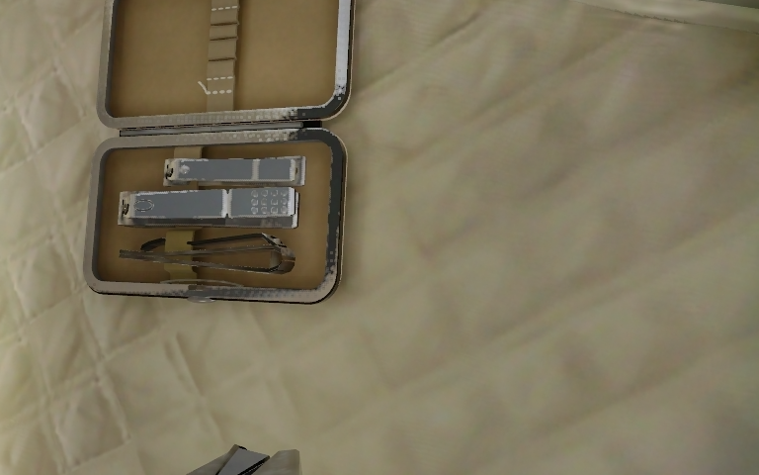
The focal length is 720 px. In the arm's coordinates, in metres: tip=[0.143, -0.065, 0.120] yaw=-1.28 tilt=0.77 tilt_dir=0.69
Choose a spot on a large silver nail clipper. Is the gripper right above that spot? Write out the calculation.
Large silver nail clipper: pixel (158, 206)
Spot straight below the gripper: (487, 368)
Offset right in the picture ≈ -0.115 m
Offset up in the picture ≈ 0.055 m
Picture right, in the arm's axes = (cos(yaw), sin(yaw)) = (cos(-1.28), sin(-1.28)) = (0.287, -0.958)
Picture up, in the arm's axes = (-sin(yaw), cos(yaw)) = (0.958, 0.287)
Move = offset right × picture right + offset up × picture up = -0.115 × (0.287, -0.958) + 0.055 × (0.958, 0.287) = (0.020, 0.126) m
Target = tip + move = (0.143, -0.065) + (0.020, 0.126) = (0.163, 0.061) m
Distance to move = √(0.020² + 0.126²) = 0.128 m
Lined up (within 0.02 m)? 0.128 ≥ 0.02, so no
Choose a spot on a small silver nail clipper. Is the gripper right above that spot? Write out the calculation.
Small silver nail clipper: pixel (262, 173)
Spot straight below the gripper: (487, 368)
Offset right in the picture ≈ -0.076 m
Offset up in the picture ≈ 0.066 m
Picture right, in the arm's axes = (cos(yaw), sin(yaw)) = (cos(-1.28), sin(-1.28)) = (0.287, -0.958)
Picture up, in the arm's axes = (-sin(yaw), cos(yaw)) = (0.958, 0.287)
Move = offset right × picture right + offset up × picture up = -0.076 × (0.287, -0.958) + 0.066 × (0.958, 0.287) = (0.041, 0.092) m
Target = tip + move = (0.143, -0.065) + (0.041, 0.092) = (0.184, 0.027) m
Distance to move = √(0.041² + 0.092²) = 0.101 m
Lined up (within 0.02 m)? 0.101 ≥ 0.02, so no
